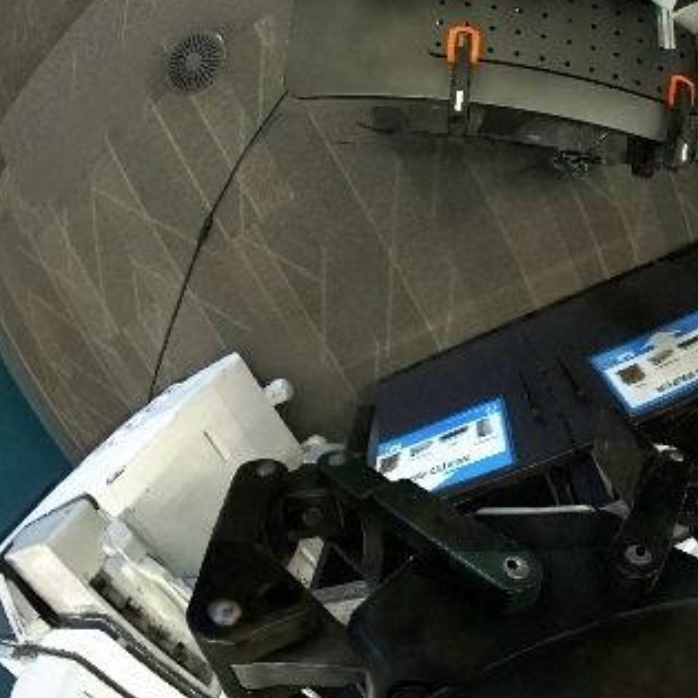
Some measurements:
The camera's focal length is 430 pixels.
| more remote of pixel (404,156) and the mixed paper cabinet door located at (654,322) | pixel (404,156) |
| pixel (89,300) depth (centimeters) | 148.6 |
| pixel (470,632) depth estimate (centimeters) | 5.9 |
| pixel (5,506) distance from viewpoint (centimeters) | 133.8 |
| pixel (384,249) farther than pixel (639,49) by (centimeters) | 89.5 |
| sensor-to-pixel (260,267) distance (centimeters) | 129.2 |
